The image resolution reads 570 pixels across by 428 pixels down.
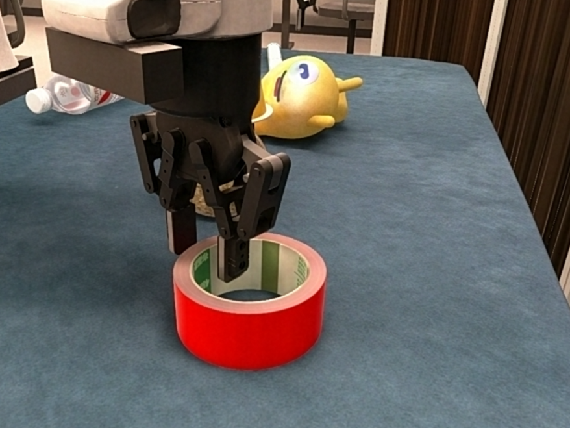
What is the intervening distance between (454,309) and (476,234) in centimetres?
13.3

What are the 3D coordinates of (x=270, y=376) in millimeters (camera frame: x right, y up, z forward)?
(-9, -104, 362)

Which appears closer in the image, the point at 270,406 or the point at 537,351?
the point at 270,406

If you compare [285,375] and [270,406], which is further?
[285,375]

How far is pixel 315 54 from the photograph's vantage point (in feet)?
4.240

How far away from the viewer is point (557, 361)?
38.5 cm

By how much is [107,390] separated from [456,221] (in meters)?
0.371

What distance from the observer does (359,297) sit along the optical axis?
443mm

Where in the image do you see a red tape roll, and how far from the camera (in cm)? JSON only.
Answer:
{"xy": [256, 341], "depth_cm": 35.6}

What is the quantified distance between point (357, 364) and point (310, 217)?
0.698ft

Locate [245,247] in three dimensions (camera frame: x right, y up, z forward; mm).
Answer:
(-28, -23, 394)

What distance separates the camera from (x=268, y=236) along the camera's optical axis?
1.422ft

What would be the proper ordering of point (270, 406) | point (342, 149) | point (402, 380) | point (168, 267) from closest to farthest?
point (270, 406)
point (402, 380)
point (168, 267)
point (342, 149)

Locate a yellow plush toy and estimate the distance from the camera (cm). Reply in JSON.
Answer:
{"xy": [317, 97], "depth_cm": 70.0}

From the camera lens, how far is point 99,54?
29.4 cm

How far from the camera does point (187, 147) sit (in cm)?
37.8

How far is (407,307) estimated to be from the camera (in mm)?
434

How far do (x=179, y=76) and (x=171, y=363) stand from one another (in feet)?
0.612

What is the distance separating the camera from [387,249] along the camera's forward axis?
20.19 inches
